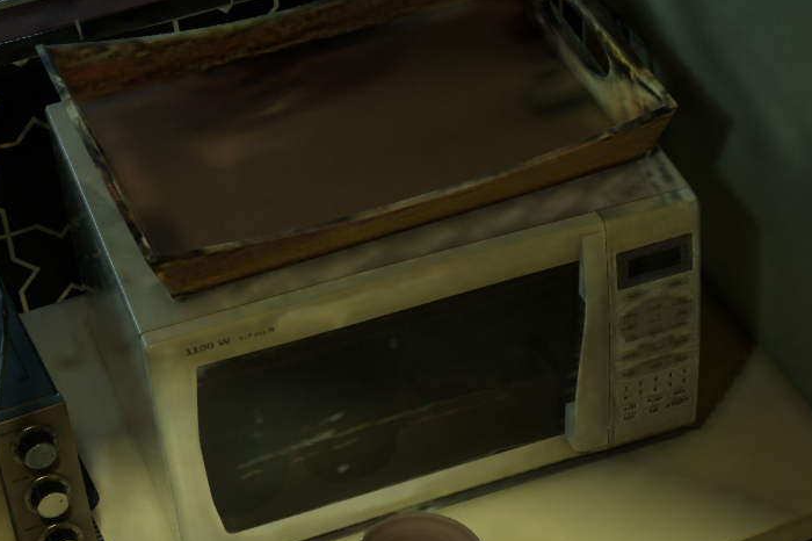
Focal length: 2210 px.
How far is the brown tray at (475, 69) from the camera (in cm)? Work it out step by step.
Actual size ≈ 50.0 cm
Edge pixels: (99, 174), (611, 25)
Size in pixels = √((611 − 99)² + (174 − 25)²) = 533 px
Depth = focal length × actual size ÷ size in pixels = 2210 × 50.0 ÷ 533 = 207.3 cm
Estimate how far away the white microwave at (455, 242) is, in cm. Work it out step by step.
Actual size ≈ 56.9 cm
Edge pixels: (100, 349), (681, 175)
Size in pixels = √((681 − 100)² + (349 − 175)²) = 606 px
Depth = focal length × actual size ÷ size in pixels = 2210 × 56.9 ÷ 606 = 207.5 cm
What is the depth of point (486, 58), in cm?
217.0
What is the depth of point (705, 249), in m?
2.359
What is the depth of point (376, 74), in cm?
215.5
